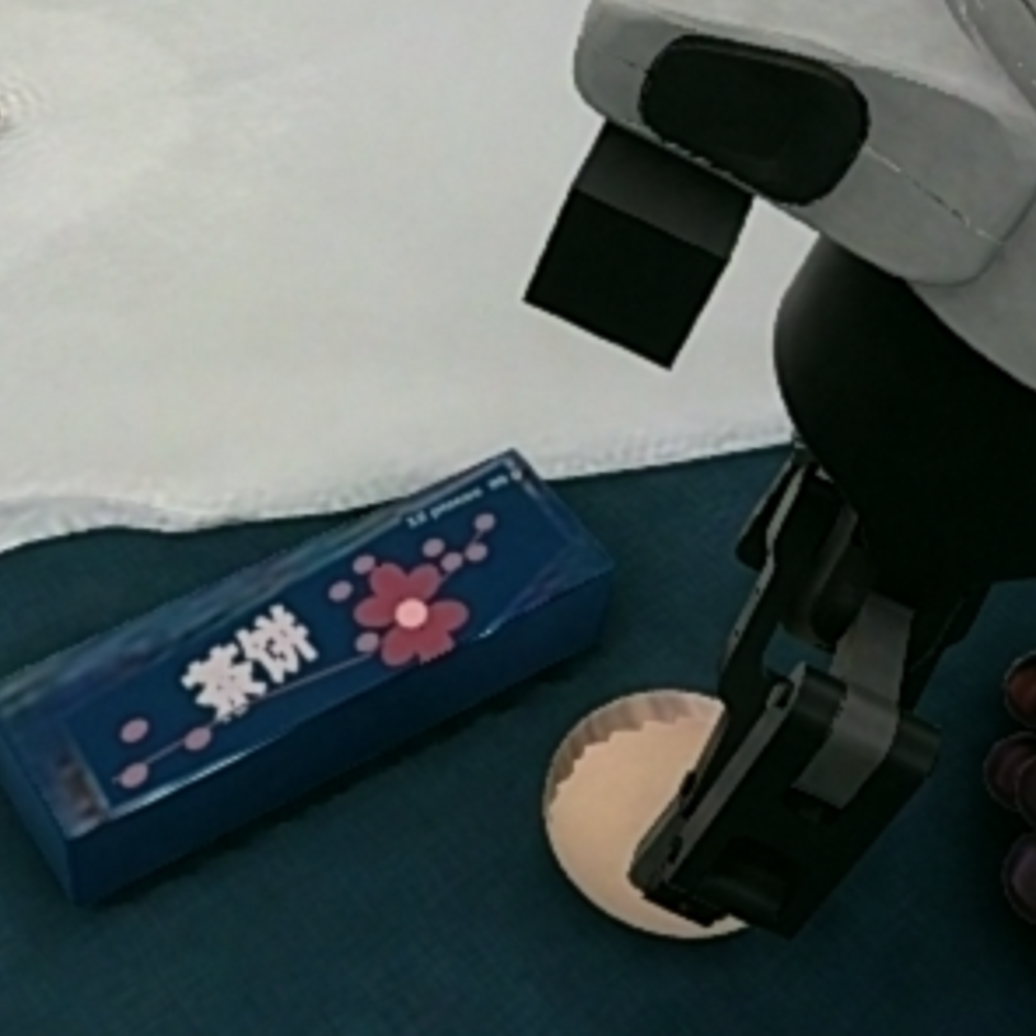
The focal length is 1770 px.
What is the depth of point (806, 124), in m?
0.246
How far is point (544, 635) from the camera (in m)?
0.472
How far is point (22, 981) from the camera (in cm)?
41.0
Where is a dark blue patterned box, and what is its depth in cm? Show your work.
Pixel: (288, 677)
Endpoints: (14, 806), (580, 523)
Apparent size = √((580 - 14)² + (806 - 523)²) = 633 px
True size ≈ 16.0 cm
Depth = focal length · true size / apparent size = 1770 · 16.0 / 633 = 44.7 cm
